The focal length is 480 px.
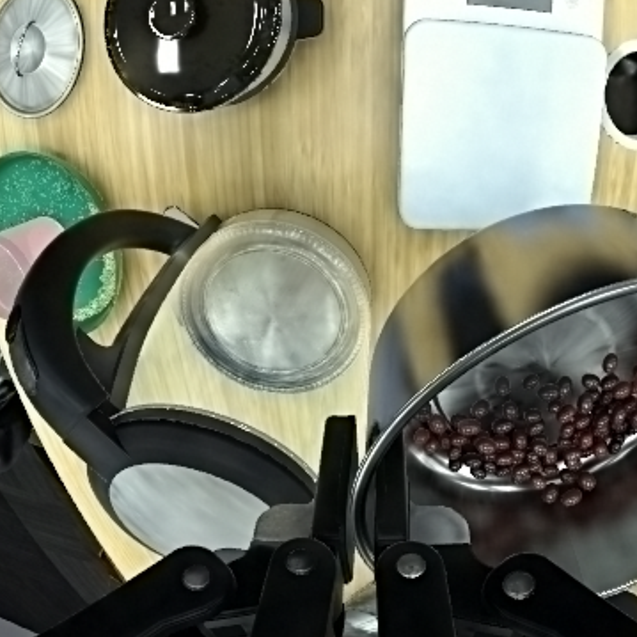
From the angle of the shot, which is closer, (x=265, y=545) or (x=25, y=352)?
(x=265, y=545)

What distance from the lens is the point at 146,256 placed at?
0.410m

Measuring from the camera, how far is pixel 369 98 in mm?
320

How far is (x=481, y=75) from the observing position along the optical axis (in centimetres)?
27.8

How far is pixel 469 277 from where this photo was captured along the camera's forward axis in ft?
0.326

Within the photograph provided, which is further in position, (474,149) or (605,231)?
(474,149)

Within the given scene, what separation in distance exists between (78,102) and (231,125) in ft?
0.468

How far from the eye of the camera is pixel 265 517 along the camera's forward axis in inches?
3.74

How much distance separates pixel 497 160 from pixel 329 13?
16.2cm

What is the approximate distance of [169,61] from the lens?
25.2 cm

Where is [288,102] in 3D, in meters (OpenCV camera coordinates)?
(-0.025, -0.158, 0.329)

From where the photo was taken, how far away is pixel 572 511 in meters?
0.150

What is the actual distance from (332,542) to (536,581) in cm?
3.8

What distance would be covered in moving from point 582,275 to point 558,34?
0.917 ft

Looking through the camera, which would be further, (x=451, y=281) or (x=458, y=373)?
(x=451, y=281)

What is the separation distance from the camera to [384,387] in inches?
4.20

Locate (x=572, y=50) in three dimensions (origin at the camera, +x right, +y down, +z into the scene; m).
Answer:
(0.172, -0.180, 0.259)

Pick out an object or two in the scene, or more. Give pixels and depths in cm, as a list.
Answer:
- silver lid (50,43): 31.3 cm
- scale (490,48): 26.8 cm
- clear kettle (210,323): 23.6 cm
